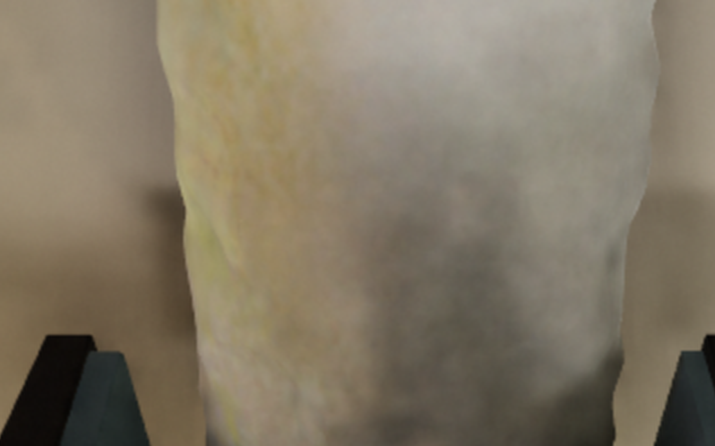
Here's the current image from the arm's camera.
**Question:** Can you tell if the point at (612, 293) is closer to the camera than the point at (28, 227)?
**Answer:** yes

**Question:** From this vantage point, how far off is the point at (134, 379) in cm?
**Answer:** The camera is 12.6 cm from the point at (134, 379).

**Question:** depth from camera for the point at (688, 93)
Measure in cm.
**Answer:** About 10.9 cm.

